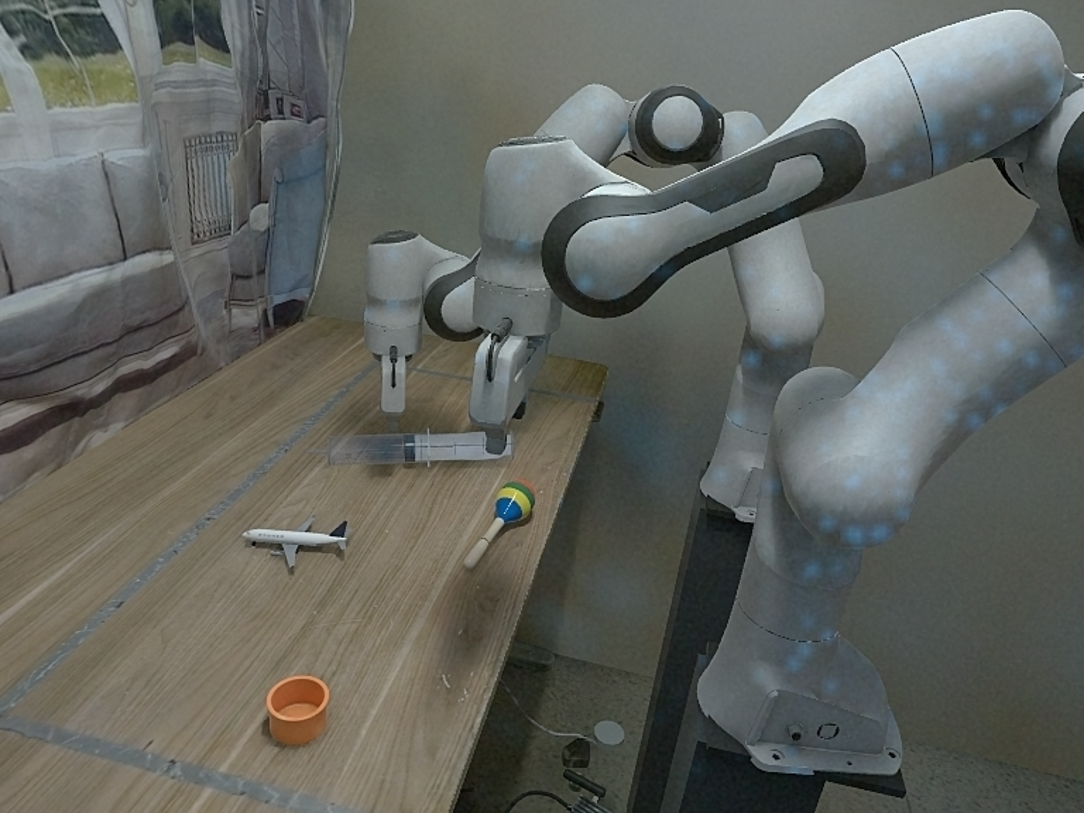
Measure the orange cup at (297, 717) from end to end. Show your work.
True span: about 6.7 cm
Edge pixels: (297, 676), (297, 744)
Apparent span = 744 - 676 = 68 px
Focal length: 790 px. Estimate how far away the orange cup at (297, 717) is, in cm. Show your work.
Depth = focal length * true span / apparent span = 790 * 6.7 / 68 = 77.8 cm
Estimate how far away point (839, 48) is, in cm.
151.8
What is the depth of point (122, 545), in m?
1.05
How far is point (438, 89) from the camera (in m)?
1.71
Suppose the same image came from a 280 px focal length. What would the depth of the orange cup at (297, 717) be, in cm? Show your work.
Depth = focal length * true span / apparent span = 280 * 6.7 / 68 = 27.6 cm
